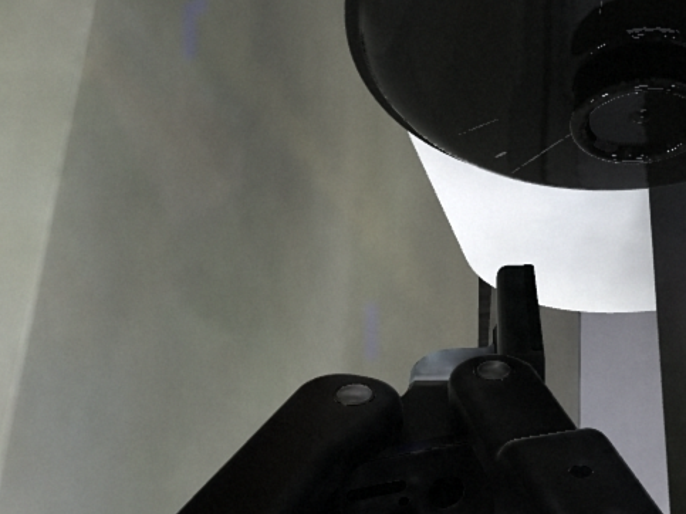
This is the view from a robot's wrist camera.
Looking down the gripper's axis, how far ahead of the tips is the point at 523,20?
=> That'd be 1.5 inches.
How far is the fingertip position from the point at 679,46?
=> The gap is 2.2 inches.
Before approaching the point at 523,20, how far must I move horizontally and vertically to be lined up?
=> That's 0.9 inches left and 1.7 inches up.
